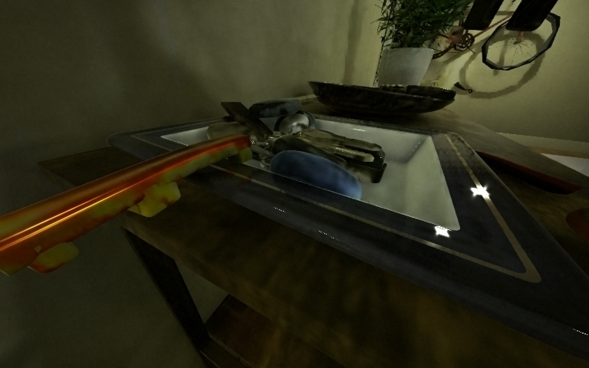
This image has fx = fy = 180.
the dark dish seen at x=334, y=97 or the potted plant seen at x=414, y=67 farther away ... The potted plant.
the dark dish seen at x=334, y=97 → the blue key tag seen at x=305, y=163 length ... 29.7 centimetres.
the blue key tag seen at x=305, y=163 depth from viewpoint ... 5.5 centimetres.
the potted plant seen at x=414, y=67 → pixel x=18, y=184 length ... 87.4 centimetres.
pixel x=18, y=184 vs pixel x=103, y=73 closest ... Pixel x=18, y=184.
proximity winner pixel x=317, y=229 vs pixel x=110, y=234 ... Pixel x=317, y=229.
